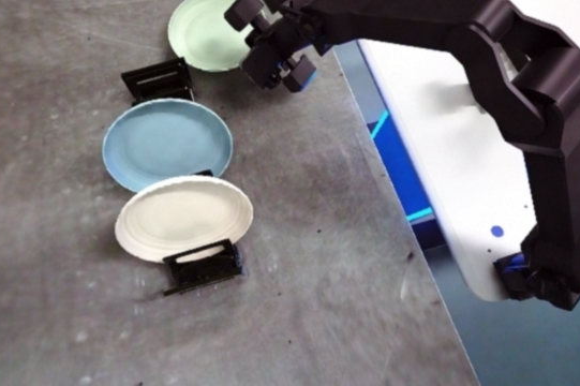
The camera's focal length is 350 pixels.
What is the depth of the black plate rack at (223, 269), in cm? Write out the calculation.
Real size ~ 11.4 cm
Edges: (171, 276), (239, 256)
Size in pixels = sqrt((239 - 171)**2 + (276 - 256)**2) = 71 px
Depth = focal length * real size / size in pixels = 350 * 11.4 / 71 = 56.2 cm
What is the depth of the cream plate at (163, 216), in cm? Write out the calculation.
Real size ~ 19.4 cm
Edges: (115, 233), (248, 199)
Size in pixels = sqrt((248 - 115)**2 + (233 - 199)**2) = 137 px
Depth = focal length * real size / size in pixels = 350 * 19.4 / 137 = 49.6 cm
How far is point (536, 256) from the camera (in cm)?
43.6
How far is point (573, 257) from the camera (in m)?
0.402
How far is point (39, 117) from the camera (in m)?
0.696
